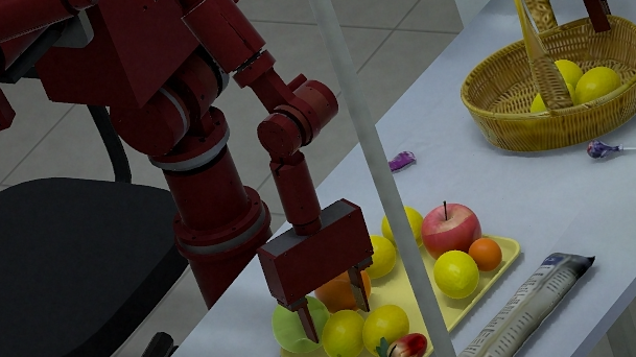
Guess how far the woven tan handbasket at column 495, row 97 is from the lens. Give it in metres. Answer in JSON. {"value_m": 4.55}
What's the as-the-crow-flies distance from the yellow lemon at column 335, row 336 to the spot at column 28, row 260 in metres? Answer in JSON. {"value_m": 1.10}
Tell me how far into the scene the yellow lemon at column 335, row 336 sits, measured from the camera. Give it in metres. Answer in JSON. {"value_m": 4.12}
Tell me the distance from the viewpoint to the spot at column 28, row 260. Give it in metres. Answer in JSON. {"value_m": 5.10}
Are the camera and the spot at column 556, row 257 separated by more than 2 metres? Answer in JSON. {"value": true}
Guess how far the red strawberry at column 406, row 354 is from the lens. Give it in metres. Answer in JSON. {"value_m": 4.07}
